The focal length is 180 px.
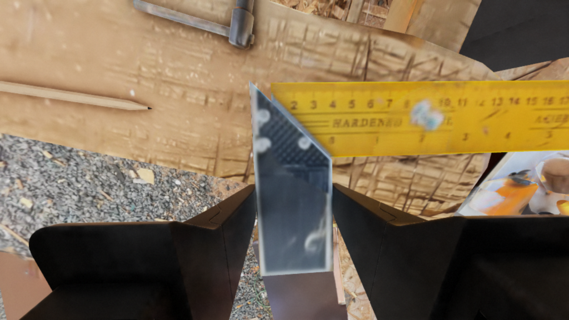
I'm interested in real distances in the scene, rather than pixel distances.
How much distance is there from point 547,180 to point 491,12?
533 mm

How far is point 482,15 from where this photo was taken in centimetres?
42.5

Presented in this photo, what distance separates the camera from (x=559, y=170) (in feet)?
1.69

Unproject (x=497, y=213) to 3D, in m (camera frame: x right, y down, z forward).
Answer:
(0.641, 0.161, 0.535)

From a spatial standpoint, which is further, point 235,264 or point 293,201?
point 293,201

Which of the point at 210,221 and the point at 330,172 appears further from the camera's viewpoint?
the point at 330,172

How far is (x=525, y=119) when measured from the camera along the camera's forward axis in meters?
0.10

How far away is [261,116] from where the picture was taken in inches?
3.48

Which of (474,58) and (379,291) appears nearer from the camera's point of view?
(379,291)

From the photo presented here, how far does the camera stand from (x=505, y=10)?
378mm

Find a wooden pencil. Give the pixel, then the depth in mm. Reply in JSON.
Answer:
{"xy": [97, 100], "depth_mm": 142}

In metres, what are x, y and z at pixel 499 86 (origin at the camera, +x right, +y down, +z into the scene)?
(0.118, -0.040, 0.098)

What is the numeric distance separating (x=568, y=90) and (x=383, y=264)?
0.15 metres

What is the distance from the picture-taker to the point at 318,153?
0.09 m

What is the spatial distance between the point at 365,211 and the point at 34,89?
0.806ft

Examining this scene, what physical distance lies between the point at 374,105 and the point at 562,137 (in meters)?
0.12

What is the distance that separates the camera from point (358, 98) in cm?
9.5

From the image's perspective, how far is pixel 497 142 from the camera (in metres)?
0.10
